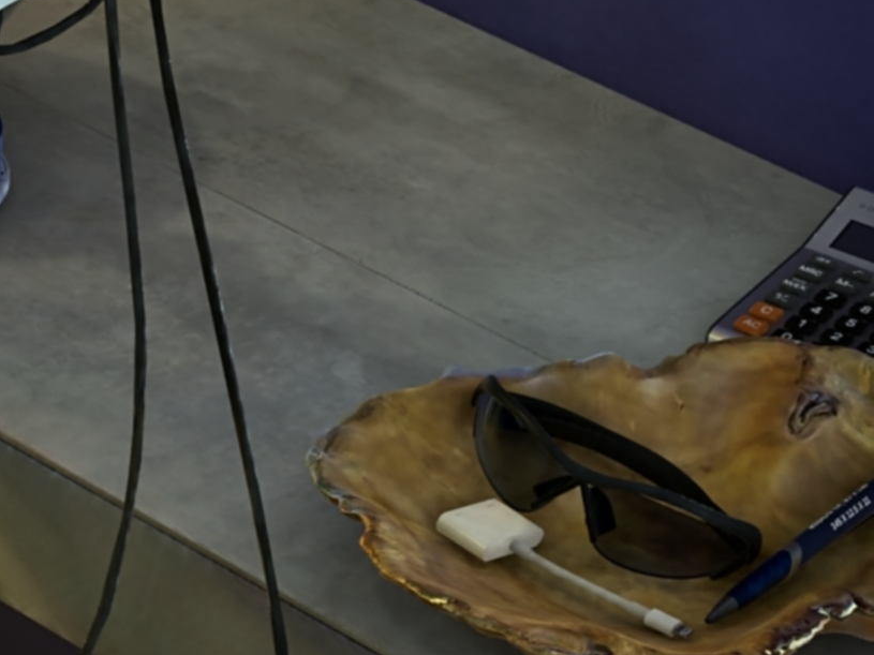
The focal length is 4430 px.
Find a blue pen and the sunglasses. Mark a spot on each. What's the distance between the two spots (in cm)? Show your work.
Blue pen: at (805, 548), depth ≈ 179.0 cm
Sunglasses: at (510, 464), depth ≈ 180.2 cm
Offset in the image plane ≈ 12.3 cm
Depth offset = 180.2 − 179.0 = 1.2 cm
Straight-line distance = √(offset in the image plane² + depth offset²) = √(12.3² + 1.2²) = 12.4 cm
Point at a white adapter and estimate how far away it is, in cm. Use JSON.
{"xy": [508, 532], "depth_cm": 178.7}
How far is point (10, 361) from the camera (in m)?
1.927
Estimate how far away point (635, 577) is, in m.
1.796
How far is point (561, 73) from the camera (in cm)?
219.5
